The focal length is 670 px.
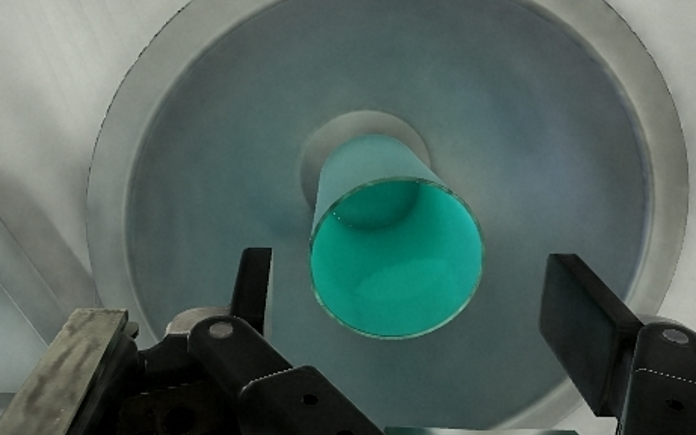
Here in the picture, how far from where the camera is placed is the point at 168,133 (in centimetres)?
18.8

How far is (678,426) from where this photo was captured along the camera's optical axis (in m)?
0.095

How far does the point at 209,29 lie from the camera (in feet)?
0.524

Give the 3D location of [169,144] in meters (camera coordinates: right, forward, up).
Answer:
(-0.052, 0.192, 0.022)

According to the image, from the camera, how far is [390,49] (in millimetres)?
215

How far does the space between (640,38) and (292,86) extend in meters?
0.105

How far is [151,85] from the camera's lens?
6.44 inches

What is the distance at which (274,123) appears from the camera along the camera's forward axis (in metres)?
0.228

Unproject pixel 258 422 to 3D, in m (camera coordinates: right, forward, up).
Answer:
(-0.013, 0.096, -0.029)

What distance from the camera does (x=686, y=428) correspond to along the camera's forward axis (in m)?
0.095

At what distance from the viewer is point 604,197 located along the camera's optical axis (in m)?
0.205

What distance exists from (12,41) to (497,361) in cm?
17.5

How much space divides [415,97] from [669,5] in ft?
0.278

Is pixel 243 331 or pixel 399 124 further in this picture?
pixel 399 124

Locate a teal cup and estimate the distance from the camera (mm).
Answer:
(403,281), 215 mm

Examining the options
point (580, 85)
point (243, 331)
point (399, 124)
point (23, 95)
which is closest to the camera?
point (243, 331)

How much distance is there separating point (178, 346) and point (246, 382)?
24 millimetres

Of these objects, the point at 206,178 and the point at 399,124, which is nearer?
the point at 206,178
